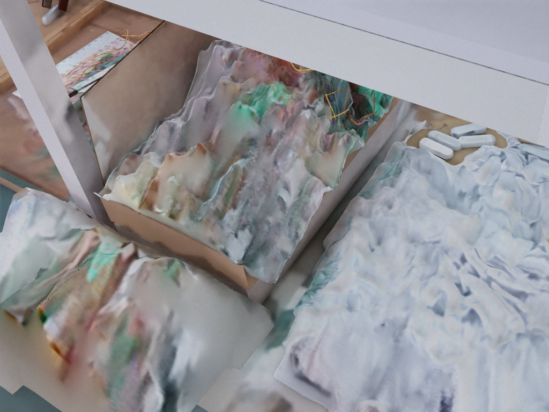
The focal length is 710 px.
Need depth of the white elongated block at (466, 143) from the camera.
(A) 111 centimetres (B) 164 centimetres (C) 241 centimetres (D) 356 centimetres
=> (A) 111 centimetres
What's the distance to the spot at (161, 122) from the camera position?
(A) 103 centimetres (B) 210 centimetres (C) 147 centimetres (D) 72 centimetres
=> (A) 103 centimetres
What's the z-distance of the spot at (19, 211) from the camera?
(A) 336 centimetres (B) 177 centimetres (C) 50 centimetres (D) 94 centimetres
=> (D) 94 centimetres
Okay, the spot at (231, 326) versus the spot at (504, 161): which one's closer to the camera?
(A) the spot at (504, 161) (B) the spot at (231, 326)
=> (B) the spot at (231, 326)
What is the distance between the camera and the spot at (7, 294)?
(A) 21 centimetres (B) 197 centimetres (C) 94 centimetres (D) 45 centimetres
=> (C) 94 centimetres
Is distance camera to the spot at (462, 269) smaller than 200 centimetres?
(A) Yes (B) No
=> (A) Yes
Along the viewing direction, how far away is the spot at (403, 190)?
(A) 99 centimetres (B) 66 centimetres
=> (A) 99 centimetres
